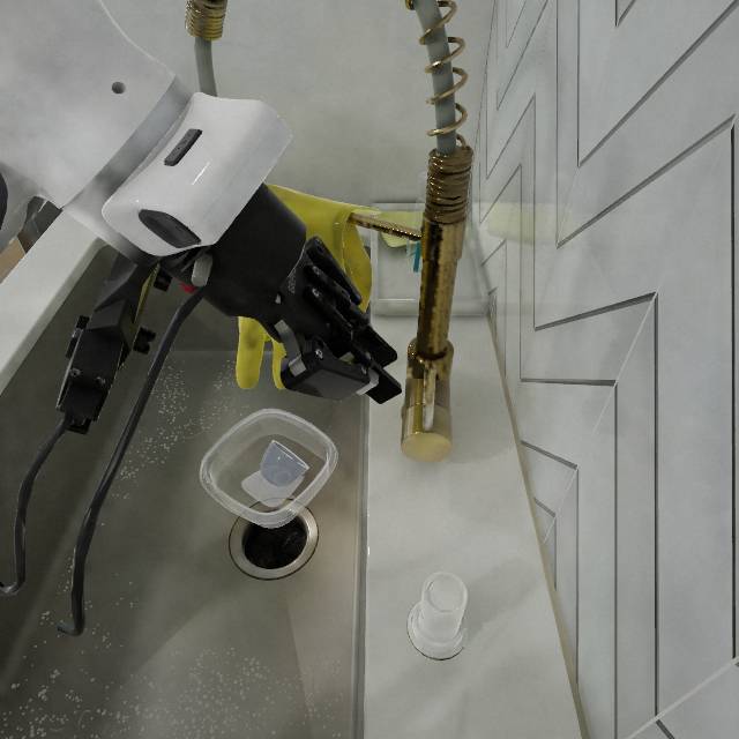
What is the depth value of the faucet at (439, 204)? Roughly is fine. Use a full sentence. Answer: Seen from the camera, the faucet at (439, 204) lies at a depth of 38 centimetres.
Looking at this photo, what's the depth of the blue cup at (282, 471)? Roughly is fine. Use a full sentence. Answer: Along the camera's viewing axis, the blue cup at (282, 471) is 74 centimetres out.
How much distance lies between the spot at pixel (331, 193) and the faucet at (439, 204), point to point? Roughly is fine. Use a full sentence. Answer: The direct distance between the spot at pixel (331, 193) and the faucet at (439, 204) works out to 49 centimetres.
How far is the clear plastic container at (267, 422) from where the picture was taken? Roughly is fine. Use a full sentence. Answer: The clear plastic container at (267, 422) lies at roughly 82 centimetres from the camera.
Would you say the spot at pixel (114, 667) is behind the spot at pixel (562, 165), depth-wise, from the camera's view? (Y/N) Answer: Y
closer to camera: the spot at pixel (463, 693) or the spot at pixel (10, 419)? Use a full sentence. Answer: For the spot at pixel (463, 693) versus the spot at pixel (10, 419), closer to the camera is the spot at pixel (463, 693).
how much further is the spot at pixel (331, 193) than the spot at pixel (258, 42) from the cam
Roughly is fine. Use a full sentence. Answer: Relative to the spot at pixel (258, 42), the spot at pixel (331, 193) is further back by 14 centimetres.
